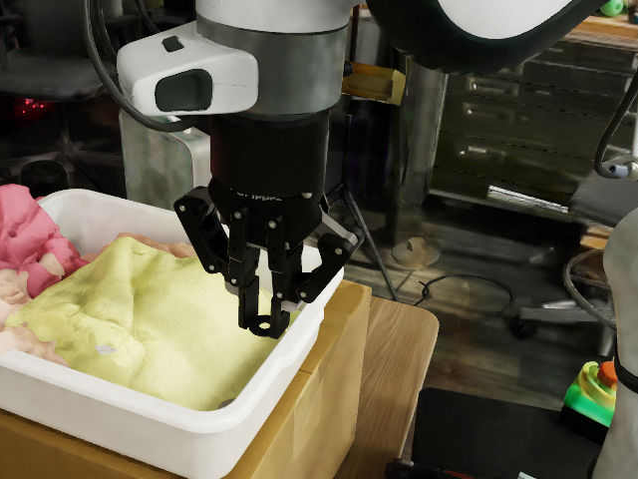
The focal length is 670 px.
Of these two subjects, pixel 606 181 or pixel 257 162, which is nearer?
pixel 257 162

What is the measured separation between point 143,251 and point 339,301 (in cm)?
23.9

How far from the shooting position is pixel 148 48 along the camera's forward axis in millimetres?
381

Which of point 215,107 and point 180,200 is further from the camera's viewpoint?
point 180,200

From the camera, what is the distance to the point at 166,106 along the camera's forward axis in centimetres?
36.1

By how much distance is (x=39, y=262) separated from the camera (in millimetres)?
679

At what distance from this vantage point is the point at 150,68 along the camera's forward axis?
0.358m

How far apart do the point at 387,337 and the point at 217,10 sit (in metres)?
0.871

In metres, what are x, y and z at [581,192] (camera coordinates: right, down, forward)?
(0.794, -0.143, 2.020)

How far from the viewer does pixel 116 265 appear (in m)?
0.624

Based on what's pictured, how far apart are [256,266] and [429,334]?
2.409ft

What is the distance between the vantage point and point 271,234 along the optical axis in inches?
17.37

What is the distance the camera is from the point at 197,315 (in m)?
0.603

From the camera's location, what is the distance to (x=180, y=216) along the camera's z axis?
47.1 centimetres

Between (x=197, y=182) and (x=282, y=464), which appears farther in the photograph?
(x=197, y=182)

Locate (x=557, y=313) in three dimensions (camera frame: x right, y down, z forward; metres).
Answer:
(0.806, 0.251, 2.257)

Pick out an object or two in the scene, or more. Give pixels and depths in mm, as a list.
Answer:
- white plastic container [65,390]: 545 mm

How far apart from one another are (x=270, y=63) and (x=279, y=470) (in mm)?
424
